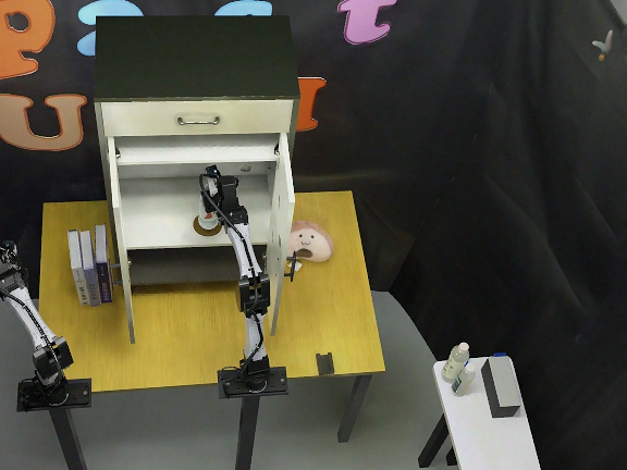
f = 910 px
Operator: How far does the tall translucent bottle near x=456, y=357 lie from the point of view of this shot in m? Digits only.
Robot: 3.03
Operator: quick q: the light blue book near x=93, y=273 under 1 meter from the cam?
Robot: no
Operator: Let me know whether the white book near x=72, y=240 is farther from the camera than 1 meter.
Robot: yes
Operator: Guess how far pixel x=170, y=50 is from the lens. Measure in m. Digits only.
Robot: 2.50
Operator: Any idea how far the white book near x=72, y=240 is from the light blue book near x=93, y=273 in m? Digits only.
Robot: 0.14
Operator: Based on this photo, what's the distance between pixel x=180, y=121 and the tall translucent bottle near x=456, y=357 in m? Digits only.
Robot: 1.24
